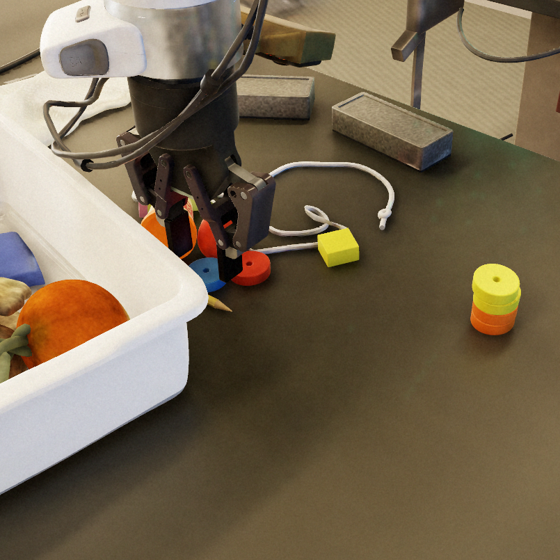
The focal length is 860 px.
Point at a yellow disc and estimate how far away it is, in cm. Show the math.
Pixel: (496, 291)
Edges: (473, 280), (518, 289)
Span in the image = sqrt((518 - 473)**2 + (289 - 280)**2) = 46 px
Real span ~ 3.4 cm
Depth = focal length * real span / span in the image = 860 * 3.4 / 46 = 63.6 cm
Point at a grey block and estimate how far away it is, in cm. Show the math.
Pixel: (350, 119)
Edges: (332, 106), (448, 156)
Span in the image = sqrt((448 - 332)**2 + (156 - 106)**2) = 126 px
Real span ~ 13.3 cm
Depth = focal length * real span / span in the image = 860 * 13.3 / 126 = 90.8 cm
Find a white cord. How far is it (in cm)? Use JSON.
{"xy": [382, 214], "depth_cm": 77.9}
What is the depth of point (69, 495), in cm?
55.5
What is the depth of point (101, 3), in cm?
56.5
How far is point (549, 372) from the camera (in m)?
0.636
